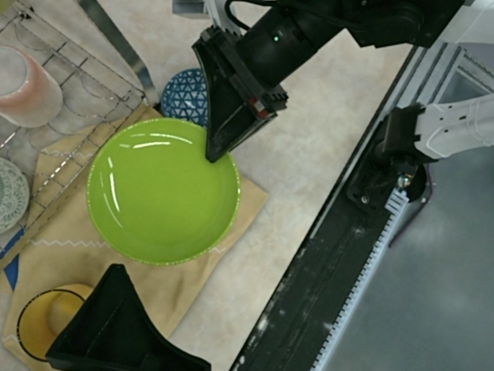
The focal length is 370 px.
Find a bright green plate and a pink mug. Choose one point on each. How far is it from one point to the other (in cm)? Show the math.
Bright green plate: pixel (164, 184), depth ≈ 38.9 cm
Pink mug: pixel (12, 81), depth ≈ 45.9 cm
Gap in the image plane ≈ 24.7 cm
Depth gap = 45.9 − 38.9 = 7.0 cm
Straight-line distance = √(gap in the image plane² + depth gap²) = √(24.7² + 7.0²) = 25.7 cm
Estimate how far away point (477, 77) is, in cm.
75.1
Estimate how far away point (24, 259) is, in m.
0.536
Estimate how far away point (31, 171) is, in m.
0.576
